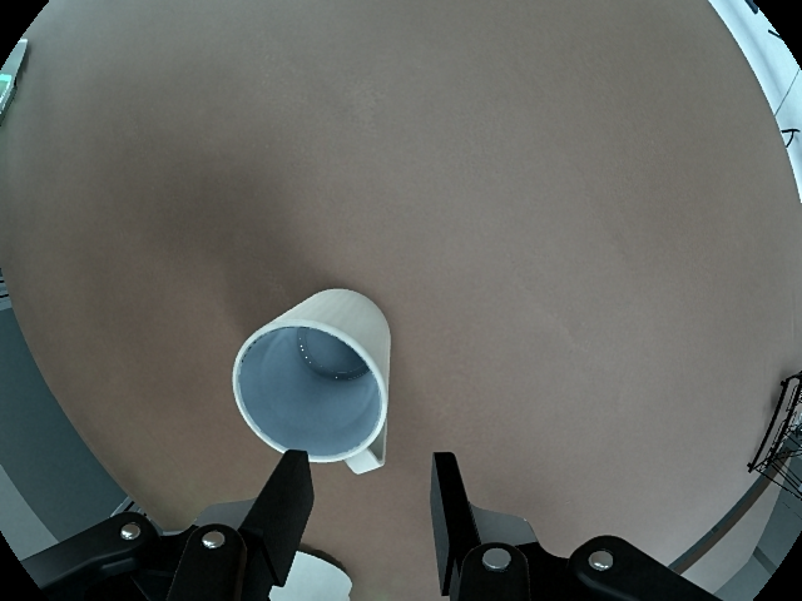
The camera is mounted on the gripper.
Tell me if the white cup located at (315, 354) is further right than the fingers. Answer: no
How should the TCP move vertically in its camera image, up or down, to point straight at pixel (446, 70)? Answer: up
From the wrist camera view, is pixel (440, 288) on the gripper's left side? Answer: no
What lateral offset do the fingertips have to make up to be aligned with pixel (221, 205)? Answer: left by 0.139 m
Sideways, where's pixel (446, 70) compared to the fingertips? Answer: right by 0.046 m
How much does the wrist need to advance for the fingertips to be even with the white cup located at (315, 354)? Answer: approximately 0.154 m
